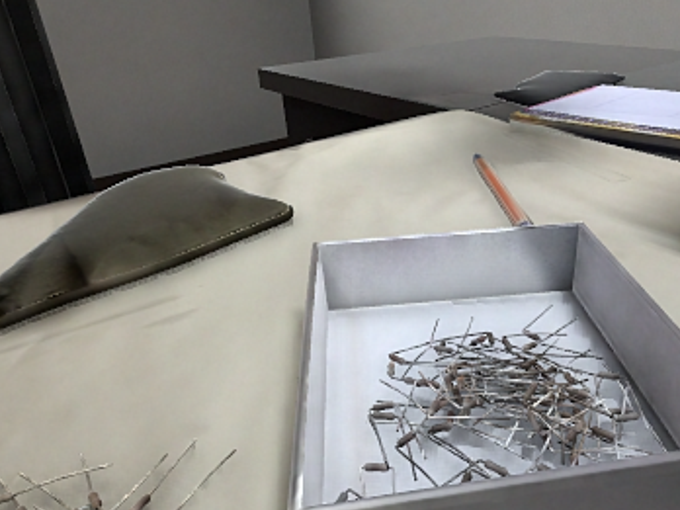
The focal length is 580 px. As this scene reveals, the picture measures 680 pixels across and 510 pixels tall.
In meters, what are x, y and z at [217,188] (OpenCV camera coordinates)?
(-0.070, -0.039, 0.361)

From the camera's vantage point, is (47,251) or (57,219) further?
(57,219)

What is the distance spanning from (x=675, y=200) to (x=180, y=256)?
0.279 metres

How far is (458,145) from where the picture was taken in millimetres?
460

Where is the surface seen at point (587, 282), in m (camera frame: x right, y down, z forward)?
(0.098, 0.011, 0.217)

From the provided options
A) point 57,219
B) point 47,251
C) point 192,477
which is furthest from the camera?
point 57,219

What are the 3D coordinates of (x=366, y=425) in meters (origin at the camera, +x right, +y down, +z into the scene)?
(0.009, 0.053, 0.177)

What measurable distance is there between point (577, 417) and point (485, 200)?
20.8cm

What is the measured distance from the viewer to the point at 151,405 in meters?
0.204

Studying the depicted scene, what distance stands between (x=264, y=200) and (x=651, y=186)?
23.9cm

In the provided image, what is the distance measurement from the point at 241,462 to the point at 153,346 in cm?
8.0

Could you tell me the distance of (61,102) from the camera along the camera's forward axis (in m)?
0.557

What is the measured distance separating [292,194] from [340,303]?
16.0cm

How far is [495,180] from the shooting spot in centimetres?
34.9

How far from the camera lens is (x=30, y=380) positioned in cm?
22.6

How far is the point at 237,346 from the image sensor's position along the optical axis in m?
0.230

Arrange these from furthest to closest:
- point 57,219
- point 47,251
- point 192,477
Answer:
1. point 57,219
2. point 47,251
3. point 192,477

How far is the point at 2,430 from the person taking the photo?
20.1 cm

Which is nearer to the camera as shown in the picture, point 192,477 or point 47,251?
point 192,477

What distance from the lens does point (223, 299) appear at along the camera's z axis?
0.266 m

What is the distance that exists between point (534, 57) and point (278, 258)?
2.462ft

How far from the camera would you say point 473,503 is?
0.113 metres
